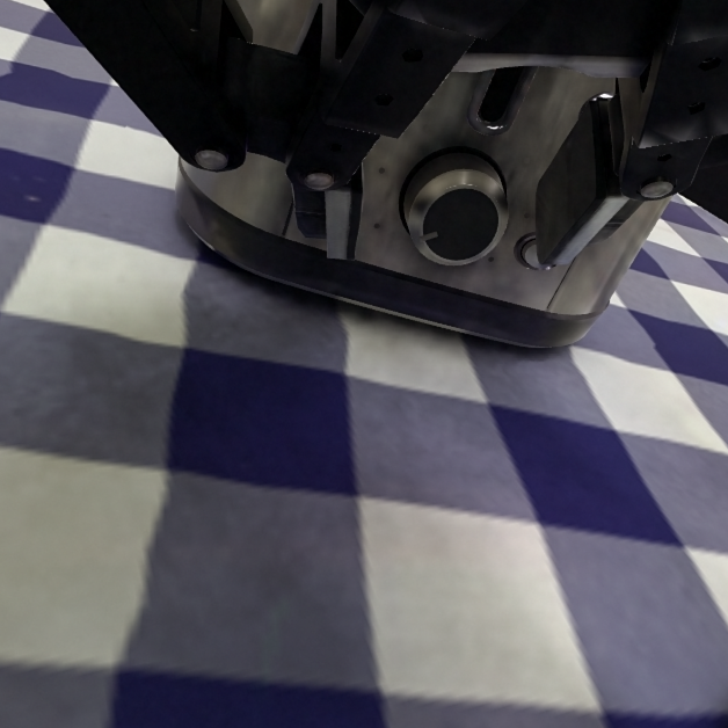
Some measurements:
> What's the camera depth reading for pixel (284, 611)? Give it in centimetres. Number only.
12
> From the camera, how far is pixel (0, 387)? Give it in centimetres. Number only.
13
> Estimate the distance from the camera to pixel (573, 296). Give it in centimetres. Number only.
20
> dist pixel (0, 387) to pixel (284, 611)? Give it in centimetres. Number only.
8
> Tell me how far into the scene pixel (217, 664) sits, measured from the camera. Give it in centimetres. Number only.
11
> Pixel (546, 33) — depth? Give it in centimetres. Number only.
8
> From this vantage point, how far off is pixel (167, 62)? Give it in centimetres. Number only.
9
> does pixel (361, 336) sit further than 10 cm away from the lens
Return a boolean.
True
